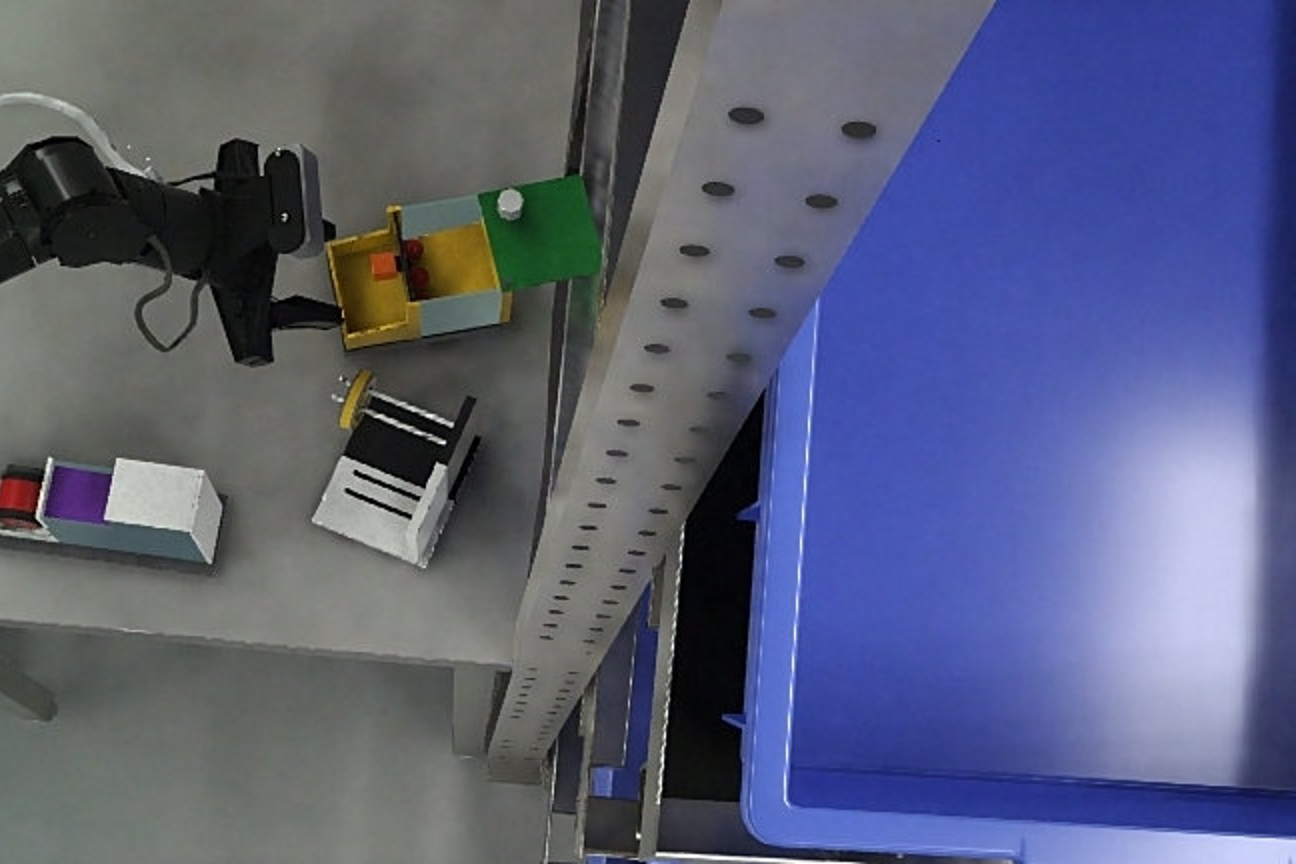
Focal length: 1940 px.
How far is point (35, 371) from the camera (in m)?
1.50
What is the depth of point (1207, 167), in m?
1.04
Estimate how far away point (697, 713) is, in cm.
102.1
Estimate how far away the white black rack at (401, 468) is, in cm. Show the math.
True size ≈ 11.5 cm
Edges: (369, 545), (426, 412)
Apparent size = √((426 − 369)² + (545 − 412)²) = 145 px
Distance = focal length × true size / apparent size = 1940 × 11.5 / 145 = 153.9 cm
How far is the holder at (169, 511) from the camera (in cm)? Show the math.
True size ≈ 14.2 cm
Edges: (38, 500), (223, 525)
Apparent size = √((223 − 38)² + (525 − 500)²) = 187 px
Distance = focal length × true size / apparent size = 1940 × 14.2 / 187 = 147.3 cm
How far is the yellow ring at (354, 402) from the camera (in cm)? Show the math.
True size ≈ 4.6 cm
Edges: (343, 427), (370, 372)
Apparent size = √((370 − 343)² + (427 − 372)²) = 61 px
Distance = focal length × true size / apparent size = 1940 × 4.6 / 61 = 146.3 cm
